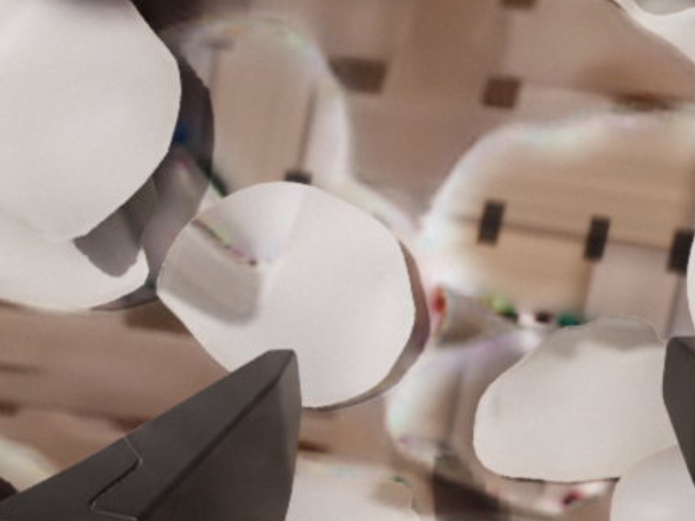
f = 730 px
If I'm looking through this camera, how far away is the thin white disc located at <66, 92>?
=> Looks like 0.14 meters.
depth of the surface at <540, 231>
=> The depth is 0.14 meters.
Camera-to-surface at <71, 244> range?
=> Looks like 0.15 meters.
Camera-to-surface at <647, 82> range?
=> Maybe 0.14 meters.
